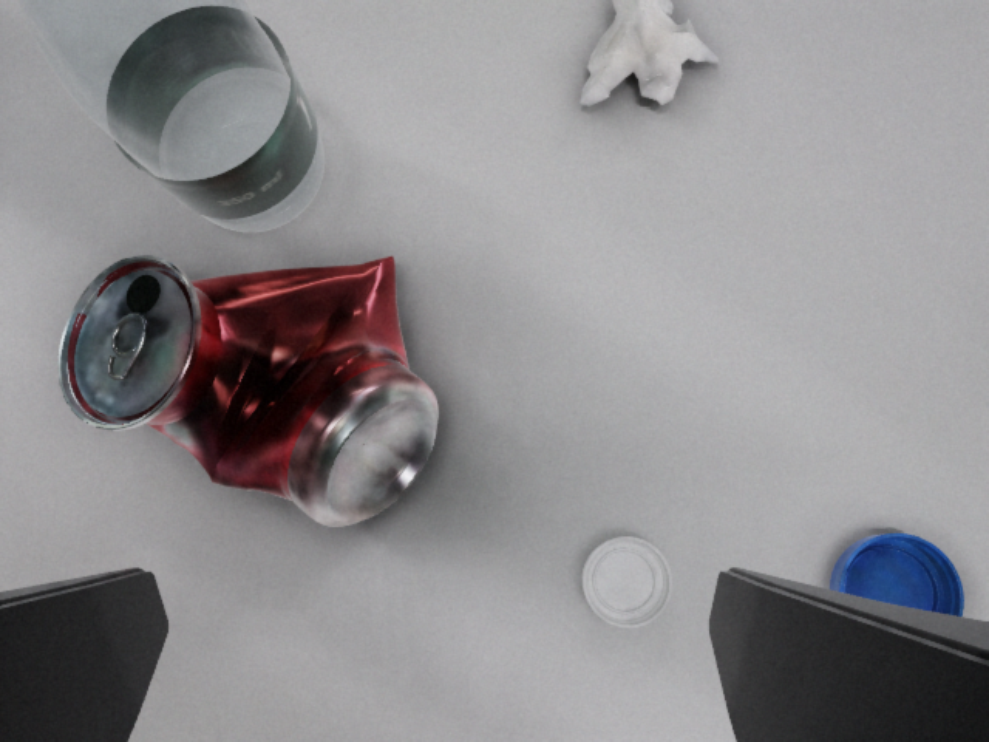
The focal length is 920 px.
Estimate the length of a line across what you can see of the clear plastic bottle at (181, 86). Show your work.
True span ≈ 5.2 cm
Edges: (117, 145), (256, 18)
Span in the image = sqrt((256 - 117)^2 + (145 - 18)^2) = 188 px
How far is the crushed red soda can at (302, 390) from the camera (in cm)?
30.3
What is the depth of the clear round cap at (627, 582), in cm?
30.7
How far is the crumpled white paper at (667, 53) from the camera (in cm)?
35.0
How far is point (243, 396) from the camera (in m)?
0.309
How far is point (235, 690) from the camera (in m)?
0.322
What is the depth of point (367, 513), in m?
0.315
